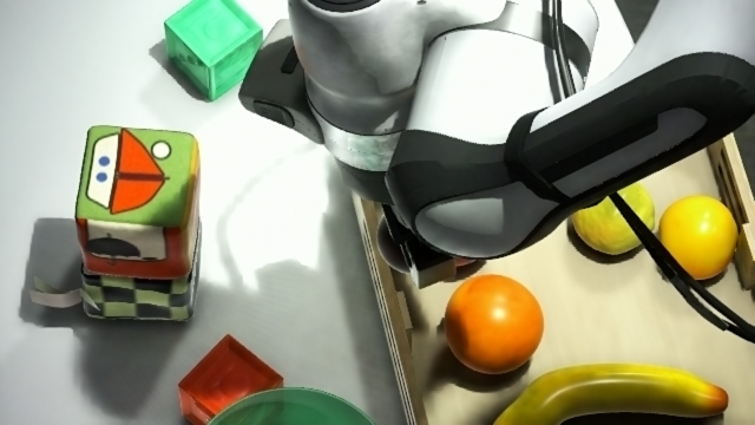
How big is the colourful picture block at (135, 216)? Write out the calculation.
Real size ≈ 10.8 cm
Edges: (131, 277), (143, 128)
Size in the image = √((143 - 131)² + (277 - 128)²) = 149 px
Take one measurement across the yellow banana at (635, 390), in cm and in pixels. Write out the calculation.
Real size ≈ 14.4 cm
Edges: (519, 397), (718, 386)
Size in the image = √((718 - 519)² + (397 - 386)²) = 199 px
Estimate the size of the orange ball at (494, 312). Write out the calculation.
Real size ≈ 7.2 cm
Edges: (494, 273), (494, 374)
Size in the image = 374 - 273 = 101 px
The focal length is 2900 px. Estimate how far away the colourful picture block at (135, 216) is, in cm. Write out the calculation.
Distance = focal length · real size / size in the image = 2900 · 10.8 / 149 = 210.2 cm
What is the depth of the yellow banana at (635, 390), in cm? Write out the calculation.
Distance = focal length · real size / size in the image = 2900 · 14.4 / 199 = 209.8 cm
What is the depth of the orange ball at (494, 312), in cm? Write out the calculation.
Distance = focal length · real size / size in the image = 2900 · 7.2 / 101 = 206.7 cm
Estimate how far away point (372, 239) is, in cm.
210.8
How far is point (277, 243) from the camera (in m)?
2.165
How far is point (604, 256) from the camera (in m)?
2.155
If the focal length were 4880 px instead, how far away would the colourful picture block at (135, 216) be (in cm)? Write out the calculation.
Distance = focal length · real size / size in the image = 4880 · 10.8 / 149 = 353.7 cm
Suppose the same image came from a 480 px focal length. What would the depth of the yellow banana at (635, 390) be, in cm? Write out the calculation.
Distance = focal length · real size / size in the image = 480 · 14.4 / 199 = 34.7 cm
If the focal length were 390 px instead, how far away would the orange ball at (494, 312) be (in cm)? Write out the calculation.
Distance = focal length · real size / size in the image = 390 · 7.2 / 101 = 27.8 cm
